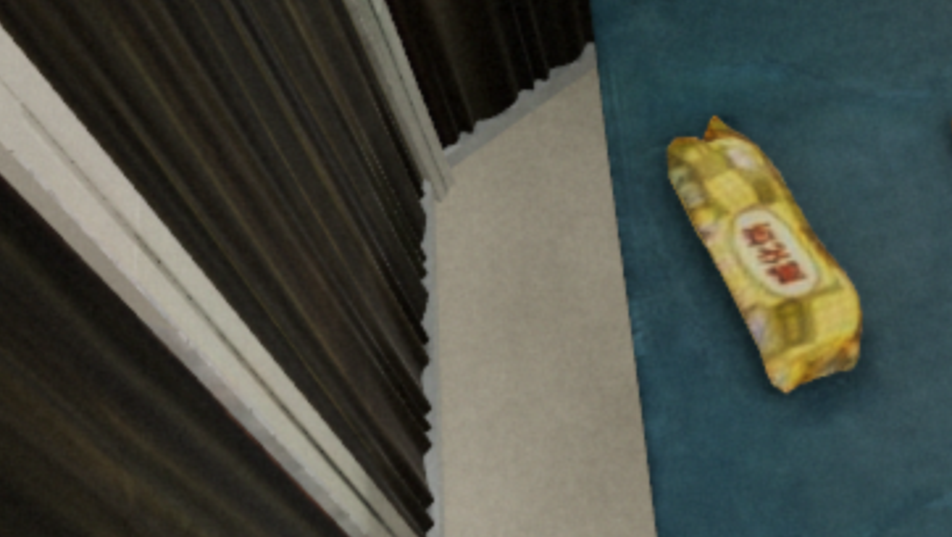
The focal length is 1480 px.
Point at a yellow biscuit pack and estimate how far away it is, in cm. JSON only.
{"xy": [732, 175], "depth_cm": 102.8}
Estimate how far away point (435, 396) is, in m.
1.77
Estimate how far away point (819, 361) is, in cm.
97.3
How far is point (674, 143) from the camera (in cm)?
106.5
